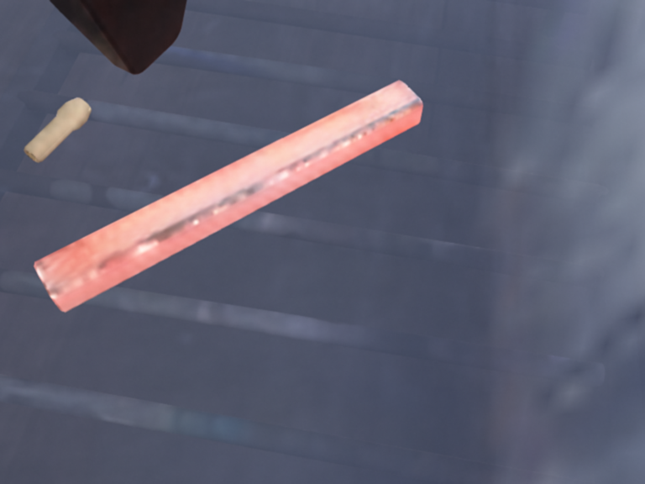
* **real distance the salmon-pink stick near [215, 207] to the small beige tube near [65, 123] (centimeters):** 3.9
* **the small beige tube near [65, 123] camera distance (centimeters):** 13.7
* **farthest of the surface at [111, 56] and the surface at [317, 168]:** surface at [317, 168]
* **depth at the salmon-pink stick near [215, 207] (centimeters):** 12.3
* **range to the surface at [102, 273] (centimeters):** 11.6
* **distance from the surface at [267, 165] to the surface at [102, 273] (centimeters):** 3.6
